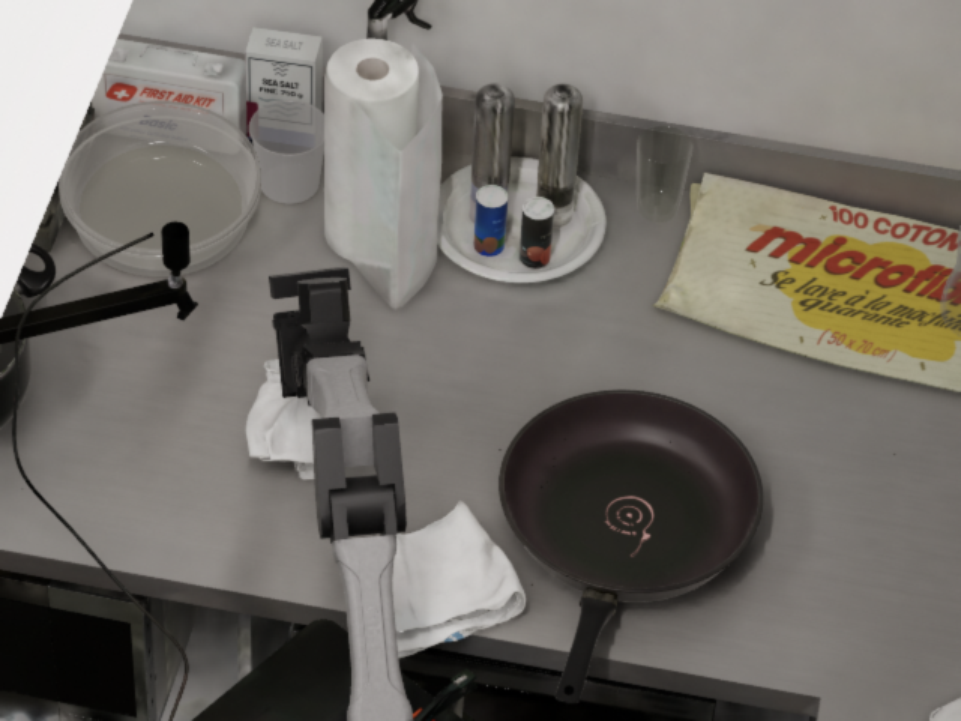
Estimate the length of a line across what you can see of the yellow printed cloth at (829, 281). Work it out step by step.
Actual span ≈ 34.0 cm
Edges: (680, 247), (939, 307)
Span in the image = sqrt((939 - 680)^2 + (307 - 247)^2) = 266 px
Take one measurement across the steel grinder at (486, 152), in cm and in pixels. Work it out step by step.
Actual span ≈ 4.9 cm
Edges: (473, 152), (511, 154)
Span in the image = sqrt((511 - 473)^2 + (154 - 152)^2) = 38 px
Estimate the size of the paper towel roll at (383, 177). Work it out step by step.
Actual span ≈ 32.9 cm
Edges: (383, 40), (383, 298)
Span in the image = 298 - 40 = 258 px
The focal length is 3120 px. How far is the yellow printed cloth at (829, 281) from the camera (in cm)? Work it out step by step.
Depth = focal length * actual span / span in the image = 3120 * 34.0 / 266 = 398.8 cm
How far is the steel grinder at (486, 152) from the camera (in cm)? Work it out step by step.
Depth = focal length * actual span / span in the image = 3120 * 4.9 / 38 = 402.3 cm
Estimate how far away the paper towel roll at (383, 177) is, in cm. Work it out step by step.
Depth = focal length * actual span / span in the image = 3120 * 32.9 / 258 = 397.9 cm
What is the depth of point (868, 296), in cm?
399.5
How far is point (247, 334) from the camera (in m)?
3.91
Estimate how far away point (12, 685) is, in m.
3.93
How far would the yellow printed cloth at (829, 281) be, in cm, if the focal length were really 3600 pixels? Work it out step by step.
Depth = focal length * actual span / span in the image = 3600 * 34.0 / 266 = 460.2 cm
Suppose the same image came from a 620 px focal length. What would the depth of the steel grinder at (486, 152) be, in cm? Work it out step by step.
Depth = focal length * actual span / span in the image = 620 * 4.9 / 38 = 79.9 cm
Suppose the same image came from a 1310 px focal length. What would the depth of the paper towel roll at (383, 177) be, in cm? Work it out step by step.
Depth = focal length * actual span / span in the image = 1310 * 32.9 / 258 = 167.1 cm
